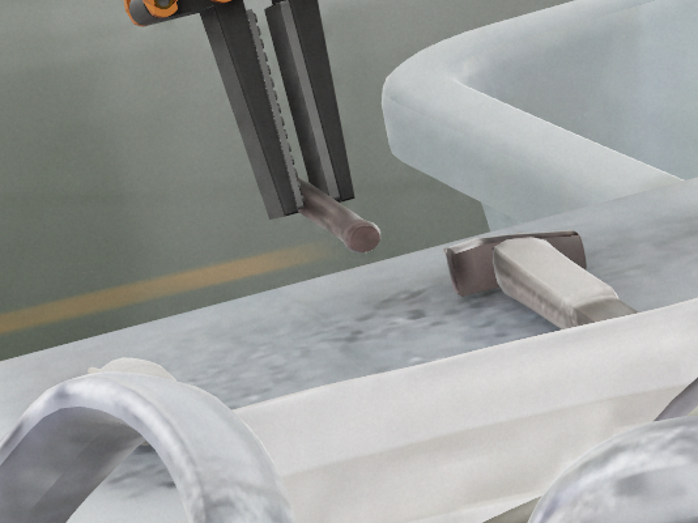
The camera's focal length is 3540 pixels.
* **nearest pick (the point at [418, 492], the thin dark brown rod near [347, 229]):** The point at [418, 492].
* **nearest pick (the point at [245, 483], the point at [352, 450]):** The point at [245, 483].
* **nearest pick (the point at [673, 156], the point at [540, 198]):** The point at [540, 198].
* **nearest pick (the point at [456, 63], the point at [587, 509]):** The point at [587, 509].
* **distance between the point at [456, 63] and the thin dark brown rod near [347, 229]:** 92.0cm.
